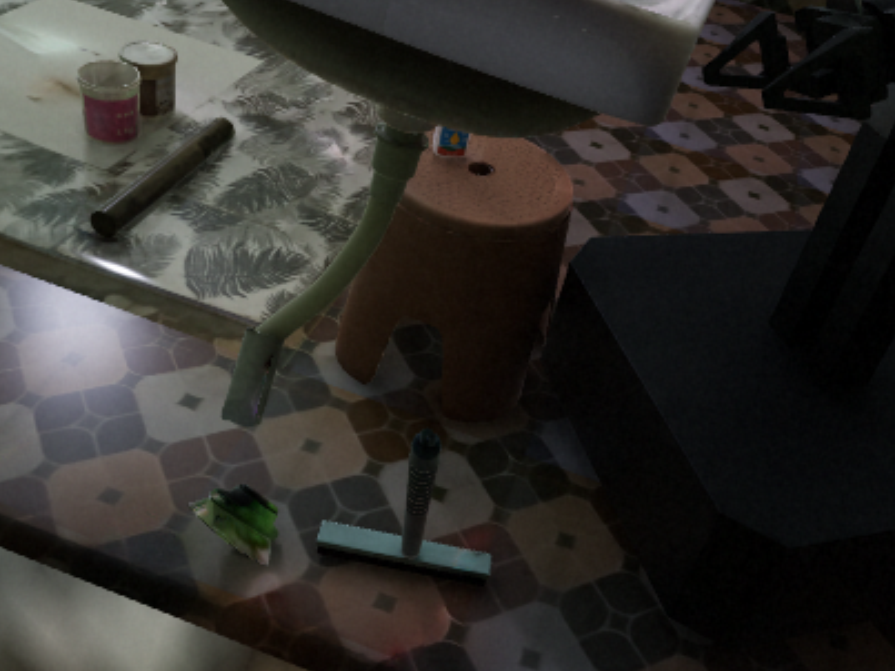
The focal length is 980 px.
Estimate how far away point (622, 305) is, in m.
1.442
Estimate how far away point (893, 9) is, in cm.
75.5
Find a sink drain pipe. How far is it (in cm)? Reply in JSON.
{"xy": [389, 181], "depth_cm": 91.3}
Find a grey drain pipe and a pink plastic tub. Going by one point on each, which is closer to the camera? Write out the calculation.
Grey drain pipe: pixel (260, 361), depth ≈ 97.9 cm
Pink plastic tub: pixel (98, 96), depth ≈ 184.8 cm
Depths: 97.9 < 184.8
Closer: grey drain pipe
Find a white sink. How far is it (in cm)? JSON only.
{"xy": [480, 41], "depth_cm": 70.8}
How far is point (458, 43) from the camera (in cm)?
71.3
